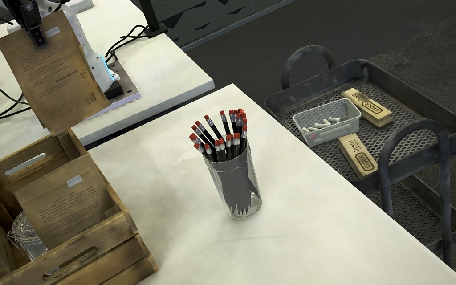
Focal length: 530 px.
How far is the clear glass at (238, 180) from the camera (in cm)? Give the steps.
Real size ≈ 7.1 cm
Edge pixels: (216, 189), (255, 175)
Apparent size = sqrt((255 - 216)^2 + (189 - 175)^2) = 41 px
Depth = focal length * real size / apparent size = 530 * 7.1 / 41 = 91.8 cm
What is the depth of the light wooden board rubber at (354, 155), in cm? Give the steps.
Real size ≈ 5.1 cm
Edge pixels: (346, 161), (366, 148)
Apparent size = sqrt((366 - 346)^2 + (161 - 148)^2) = 24 px
Depth = focal length * real size / apparent size = 530 * 5.1 / 24 = 112.6 cm
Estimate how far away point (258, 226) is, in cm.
89.6
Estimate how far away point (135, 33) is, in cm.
173.6
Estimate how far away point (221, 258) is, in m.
0.86
